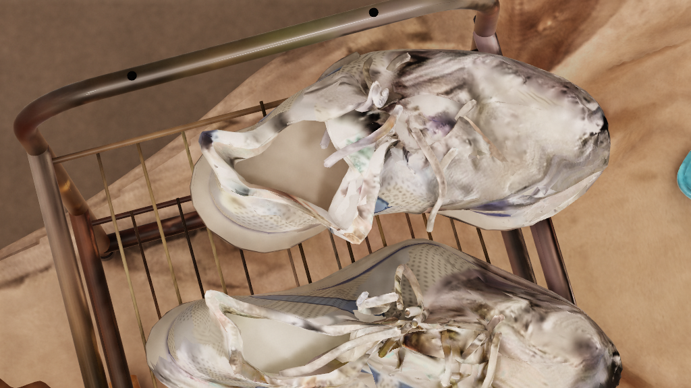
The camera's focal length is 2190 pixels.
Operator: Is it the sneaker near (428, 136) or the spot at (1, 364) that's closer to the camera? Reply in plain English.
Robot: The sneaker near (428, 136) is closest.
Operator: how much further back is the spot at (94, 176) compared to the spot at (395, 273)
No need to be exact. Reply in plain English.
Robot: Close to 1.2 m.
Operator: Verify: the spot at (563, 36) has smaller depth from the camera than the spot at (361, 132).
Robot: No.
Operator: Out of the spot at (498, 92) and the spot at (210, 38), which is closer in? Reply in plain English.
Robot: The spot at (498, 92) is closest.
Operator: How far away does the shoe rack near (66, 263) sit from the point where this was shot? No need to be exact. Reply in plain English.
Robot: The depth is 1.3 m.
